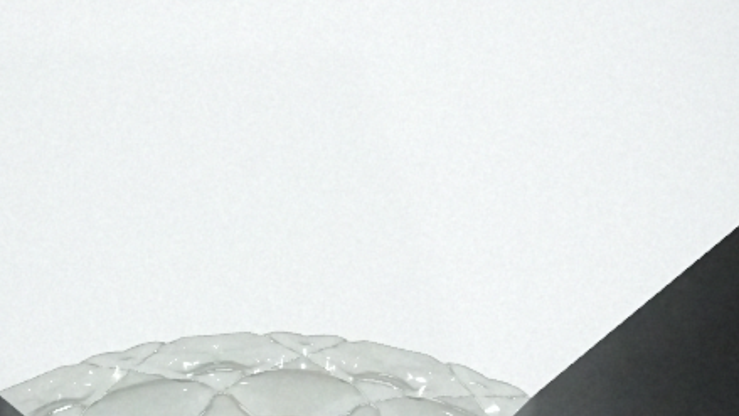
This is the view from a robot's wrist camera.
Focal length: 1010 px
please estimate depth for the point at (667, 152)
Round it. around 20 centimetres
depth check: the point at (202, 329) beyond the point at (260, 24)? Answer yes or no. no
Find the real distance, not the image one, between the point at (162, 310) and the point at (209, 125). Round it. around 5 centimetres
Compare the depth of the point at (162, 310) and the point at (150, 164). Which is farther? the point at (150, 164)
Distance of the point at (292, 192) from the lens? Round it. around 18 centimetres
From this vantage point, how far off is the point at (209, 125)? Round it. around 20 centimetres
